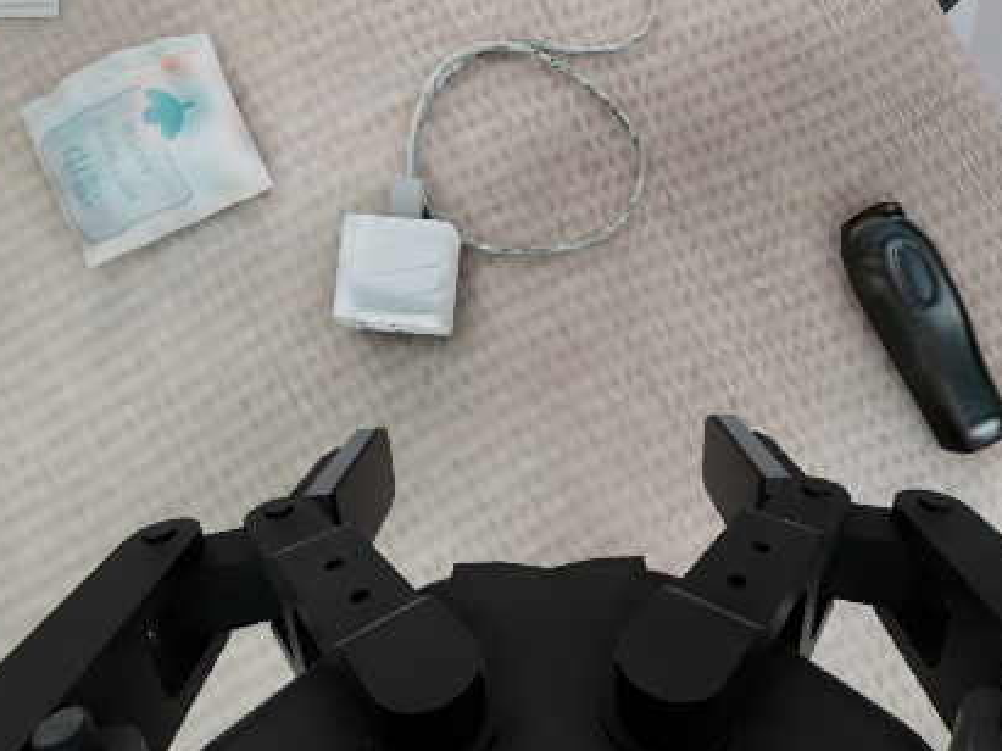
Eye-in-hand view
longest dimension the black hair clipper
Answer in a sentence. From one end to the other, the black hair clipper is roughly 0.13 m.
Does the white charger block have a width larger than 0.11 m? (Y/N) N
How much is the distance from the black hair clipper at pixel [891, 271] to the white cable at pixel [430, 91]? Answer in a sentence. The distance from the black hair clipper at pixel [891, 271] to the white cable at pixel [430, 91] is 0.24 m.
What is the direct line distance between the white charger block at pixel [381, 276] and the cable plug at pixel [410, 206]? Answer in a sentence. The distance from the white charger block at pixel [381, 276] to the cable plug at pixel [410, 206] is 0.04 m.
